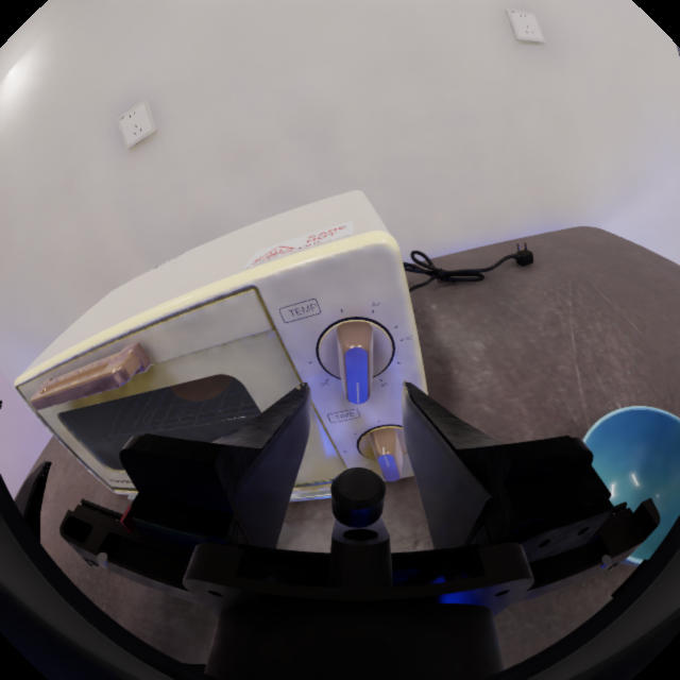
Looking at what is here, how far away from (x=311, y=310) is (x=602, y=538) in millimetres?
138

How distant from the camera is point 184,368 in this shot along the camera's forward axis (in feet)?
0.521

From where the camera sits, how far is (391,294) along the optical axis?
5.17 inches

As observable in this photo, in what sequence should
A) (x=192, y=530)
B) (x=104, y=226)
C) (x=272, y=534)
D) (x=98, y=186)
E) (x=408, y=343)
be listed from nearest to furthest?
(x=192, y=530)
(x=272, y=534)
(x=408, y=343)
(x=98, y=186)
(x=104, y=226)

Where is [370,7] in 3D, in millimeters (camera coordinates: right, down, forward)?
(60, -653, 350)

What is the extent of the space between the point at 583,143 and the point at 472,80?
1.092 ft

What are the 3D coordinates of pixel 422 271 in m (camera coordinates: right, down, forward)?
(0.137, -0.114, 0.493)

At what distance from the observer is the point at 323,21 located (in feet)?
1.210

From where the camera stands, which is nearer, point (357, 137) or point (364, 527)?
point (364, 527)

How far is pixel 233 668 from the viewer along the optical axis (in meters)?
0.024

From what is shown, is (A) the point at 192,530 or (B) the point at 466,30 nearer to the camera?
(A) the point at 192,530

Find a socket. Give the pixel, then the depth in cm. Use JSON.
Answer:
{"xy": [131, 123], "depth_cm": 43.6}

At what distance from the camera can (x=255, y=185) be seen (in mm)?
549

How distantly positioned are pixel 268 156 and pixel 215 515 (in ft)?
2.034

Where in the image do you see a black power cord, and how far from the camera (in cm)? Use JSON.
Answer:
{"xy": [438, 273], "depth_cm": 48.9}

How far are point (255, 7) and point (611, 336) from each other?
0.829 m

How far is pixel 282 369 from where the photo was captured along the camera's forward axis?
158mm

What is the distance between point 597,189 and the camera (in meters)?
0.534

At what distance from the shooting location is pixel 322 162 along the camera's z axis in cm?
53.2
